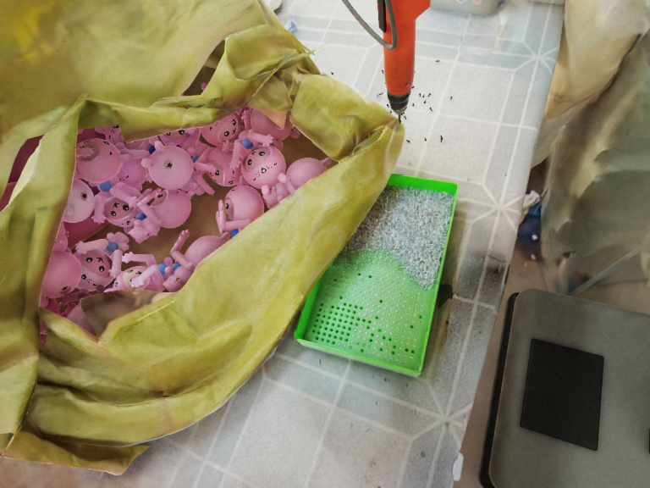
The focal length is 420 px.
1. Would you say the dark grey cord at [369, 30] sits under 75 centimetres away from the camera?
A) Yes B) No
A
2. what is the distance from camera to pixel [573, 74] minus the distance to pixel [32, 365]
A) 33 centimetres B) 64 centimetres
A
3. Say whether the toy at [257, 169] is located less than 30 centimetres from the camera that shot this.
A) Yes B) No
B
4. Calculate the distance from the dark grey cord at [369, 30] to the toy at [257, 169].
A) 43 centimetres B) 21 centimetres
B
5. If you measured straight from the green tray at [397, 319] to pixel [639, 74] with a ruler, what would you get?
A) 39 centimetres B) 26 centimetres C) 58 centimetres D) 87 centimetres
C
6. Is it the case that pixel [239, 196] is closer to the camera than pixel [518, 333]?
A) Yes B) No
A
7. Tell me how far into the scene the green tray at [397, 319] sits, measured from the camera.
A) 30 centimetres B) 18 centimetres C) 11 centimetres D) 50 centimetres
D
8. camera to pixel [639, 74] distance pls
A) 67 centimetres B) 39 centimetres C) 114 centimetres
A
